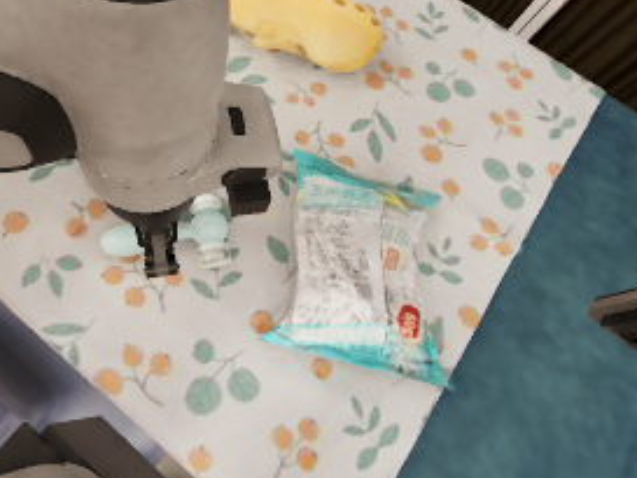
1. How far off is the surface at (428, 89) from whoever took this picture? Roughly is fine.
Roughly 65 cm.
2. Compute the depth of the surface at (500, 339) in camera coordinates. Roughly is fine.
Roughly 56 cm.
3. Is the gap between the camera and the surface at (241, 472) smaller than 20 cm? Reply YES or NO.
NO.
